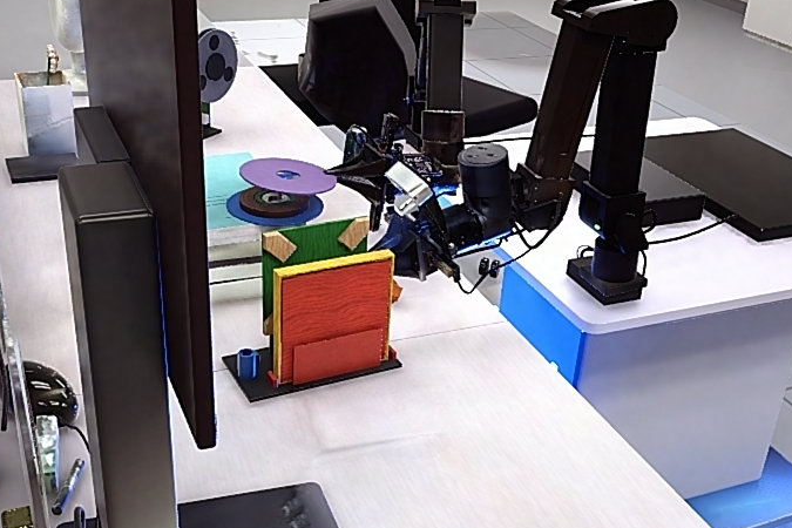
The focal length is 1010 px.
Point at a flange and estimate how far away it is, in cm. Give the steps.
Location: (257, 173)
Opposite edges: (239, 171), (336, 181)
Apparent span = √((336 − 239)² + (181 − 171)²) = 98 px
Real span ≈ 12.9 cm
Distance from the camera = focal length × real span / apparent span = 1010 × 12.9 / 98 = 132.9 cm
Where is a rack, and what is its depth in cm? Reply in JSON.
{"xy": [337, 354], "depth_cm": 114.6}
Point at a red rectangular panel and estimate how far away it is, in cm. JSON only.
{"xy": [327, 315], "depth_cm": 112.2}
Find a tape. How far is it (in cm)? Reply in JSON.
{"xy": [245, 204], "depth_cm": 131.6}
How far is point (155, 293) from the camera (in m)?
0.63
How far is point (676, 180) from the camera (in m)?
1.67
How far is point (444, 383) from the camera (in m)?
1.17
